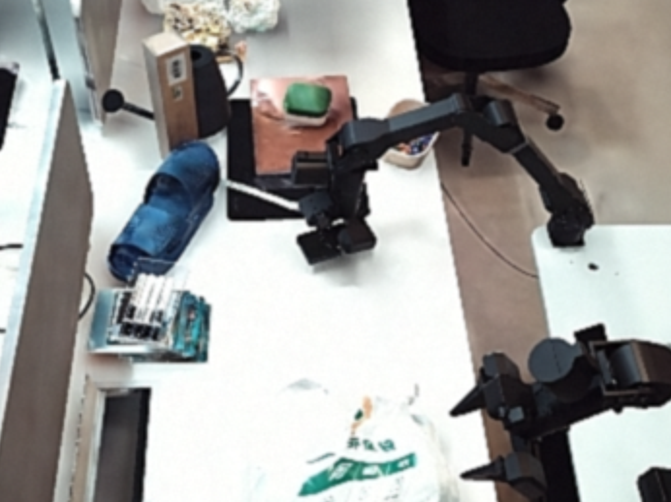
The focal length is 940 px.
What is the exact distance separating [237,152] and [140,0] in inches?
23.31

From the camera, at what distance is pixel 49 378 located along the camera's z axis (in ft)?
4.74

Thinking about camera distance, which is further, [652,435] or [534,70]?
[534,70]

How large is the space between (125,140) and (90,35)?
0.804 feet

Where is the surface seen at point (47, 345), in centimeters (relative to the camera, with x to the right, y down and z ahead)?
(-43.6, 14.4, 143.5)

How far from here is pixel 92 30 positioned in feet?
6.15

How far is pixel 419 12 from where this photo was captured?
9.178 ft

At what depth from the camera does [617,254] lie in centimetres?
185.2

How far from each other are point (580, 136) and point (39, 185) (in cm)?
217.3

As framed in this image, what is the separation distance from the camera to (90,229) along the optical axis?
1.81 meters

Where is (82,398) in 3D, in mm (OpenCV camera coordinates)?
(-429, 250, 1602)

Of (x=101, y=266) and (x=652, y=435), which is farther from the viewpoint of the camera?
(x=101, y=266)

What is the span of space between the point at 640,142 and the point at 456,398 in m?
1.86

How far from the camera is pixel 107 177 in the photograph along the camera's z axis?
1.94m

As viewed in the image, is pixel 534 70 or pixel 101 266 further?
pixel 534 70

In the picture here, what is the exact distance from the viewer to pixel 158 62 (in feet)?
5.72

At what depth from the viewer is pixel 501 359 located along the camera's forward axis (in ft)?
3.98
